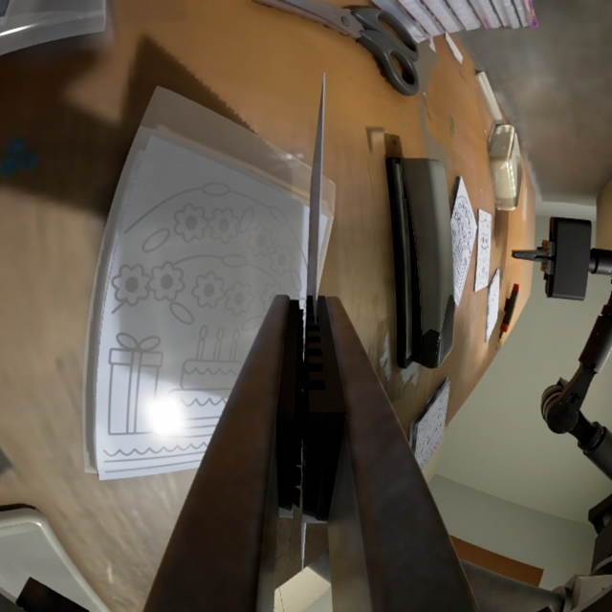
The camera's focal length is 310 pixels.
1. need distance the booklet pack at (466,16) to the grey handled scissors at (372,37)
Give it in centimeters. Roughly is fine. Answer in JSON.
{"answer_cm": 11}
2. Which sits closer to the camera, point (217,482) or point (414,214), in this frame? Answer in JSON.
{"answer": "point (217,482)"}
3. What depth does the camera see the grey handled scissors at (372,37) at, in centimeters? Roughly is fine. Answer in JSON.
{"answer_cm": 15}
4. the depth at the booklet pack at (466,16), in centimeters? Roughly is fine. Answer in JSON.
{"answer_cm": 15}
5. Estimate depth: point (582,295). Give it in centimeters. Roughly is fine. Answer in JSON.
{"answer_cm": 40}
6. How far back from the lens is point (438,190), in centimeters? Roughly is fine. Answer in JSON.
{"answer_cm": 18}
7. Point (414,214) to point (166,586), how far, in centimeters? Roughly is fine. Answer in JSON.
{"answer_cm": 22}
